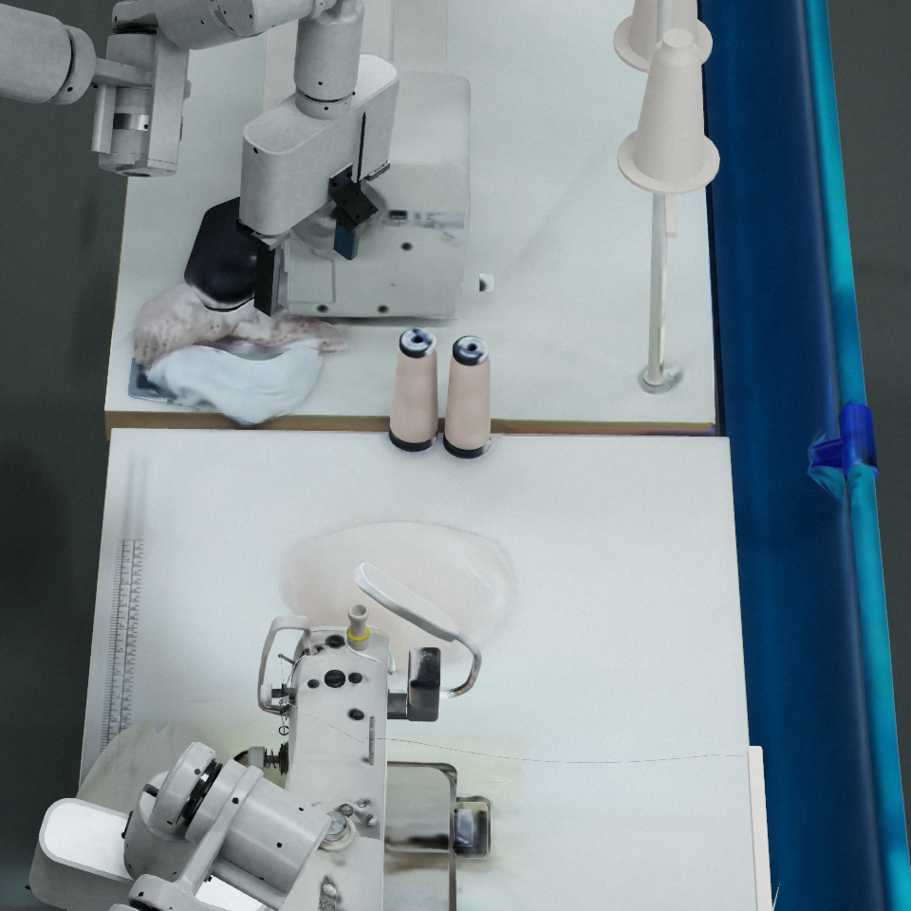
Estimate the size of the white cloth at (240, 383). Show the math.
Actual size ≈ 14.8 cm
Opposite edges: (148, 381), (313, 386)
Size in the image = √((313 - 148)² + (386 - 381)²) = 165 px
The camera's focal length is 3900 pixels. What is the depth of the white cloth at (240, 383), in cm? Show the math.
Distance = focal length · actual size / size in the image = 3900 · 14.8 / 165 = 349.8 cm
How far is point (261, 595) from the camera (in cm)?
330.8
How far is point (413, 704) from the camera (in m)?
2.950
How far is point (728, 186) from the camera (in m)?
3.977
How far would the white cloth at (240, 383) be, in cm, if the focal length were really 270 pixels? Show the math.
Distance = focal length · actual size / size in the image = 270 · 14.8 / 165 = 24.2 cm
